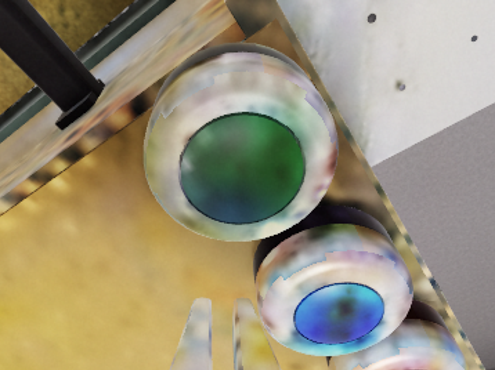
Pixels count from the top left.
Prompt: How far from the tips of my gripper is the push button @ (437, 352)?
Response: ~138mm

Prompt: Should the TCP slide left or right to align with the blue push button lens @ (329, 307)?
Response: right

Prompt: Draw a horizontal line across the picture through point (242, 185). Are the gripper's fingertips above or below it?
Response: below

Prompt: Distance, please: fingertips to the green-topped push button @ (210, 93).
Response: ~71mm

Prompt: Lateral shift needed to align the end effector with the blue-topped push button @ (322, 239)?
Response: 44mm right

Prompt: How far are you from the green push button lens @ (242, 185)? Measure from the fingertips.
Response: ~45mm

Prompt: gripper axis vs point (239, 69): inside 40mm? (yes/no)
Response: no

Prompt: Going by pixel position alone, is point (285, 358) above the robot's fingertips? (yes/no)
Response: no

